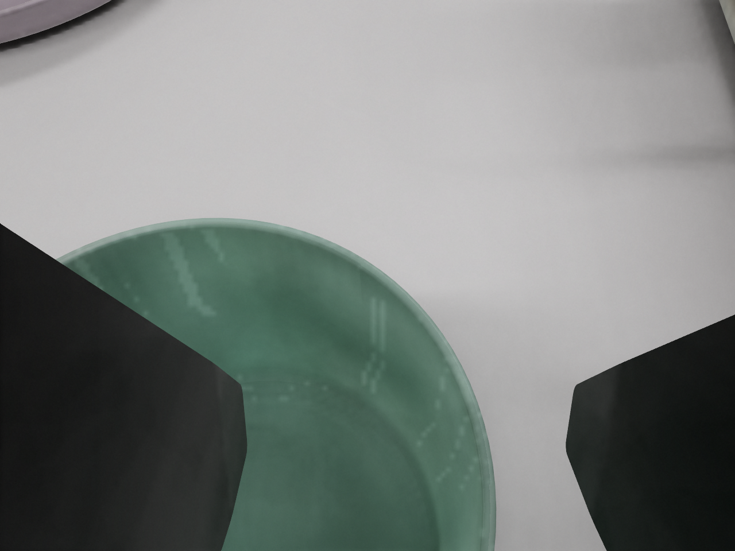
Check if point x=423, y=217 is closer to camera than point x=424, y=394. no
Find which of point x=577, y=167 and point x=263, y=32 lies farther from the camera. point x=263, y=32
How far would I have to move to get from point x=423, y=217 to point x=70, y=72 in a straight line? 6.8 inches
